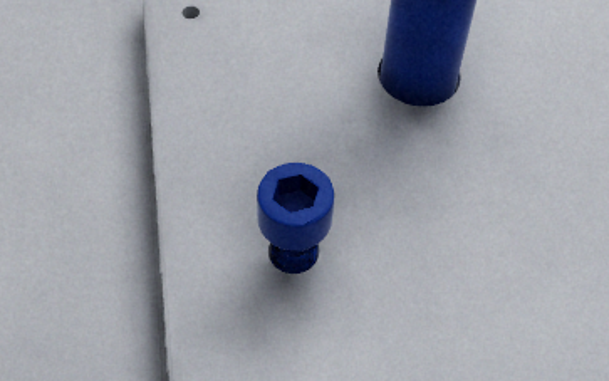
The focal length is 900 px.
<question>How far is the spot at pixel column 93, row 64 located from the blue socket-head screw located at column 297, row 200, in mm? Use a full sentence.</question>
<answer>The actual distance between the spot at pixel column 93, row 64 and the blue socket-head screw located at column 297, row 200 is close to 70 mm.</answer>
<question>In this photo, does the blue socket-head screw located at column 297, row 200 lie less than 300 mm from the point the shot was taken from? Answer yes or no.</question>
<answer>Yes</answer>
<question>I'd like to know how much farther the spot at pixel column 93, row 64 is than the spot at pixel column 494, row 234 from where the camera is. Measure in mm. Use a full sentence.</question>
<answer>The depth of the spot at pixel column 93, row 64 exceeds that of the spot at pixel column 494, row 234 by 31 mm.</answer>
<question>In this picture, how far from the camera is the spot at pixel column 502, row 336, in mm? Use a full sentence.</question>
<answer>The camera sees the spot at pixel column 502, row 336 at a depth of 154 mm.</answer>
<question>Let me know whether the spot at pixel column 269, row 376 is farther from the camera than 80 mm. Answer yes or no.</question>
<answer>Yes</answer>
